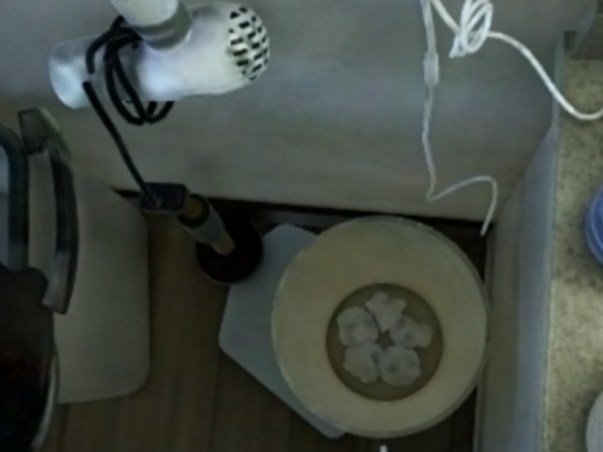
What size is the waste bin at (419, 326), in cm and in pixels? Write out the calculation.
Physical size ≈ 26.4 cm
Edges: (302, 248), (459, 405)
Size in pixels = √((459 - 302)² + (405 - 248)²) = 222 px
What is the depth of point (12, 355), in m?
0.879
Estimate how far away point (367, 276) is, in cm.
141.0
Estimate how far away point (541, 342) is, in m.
0.627
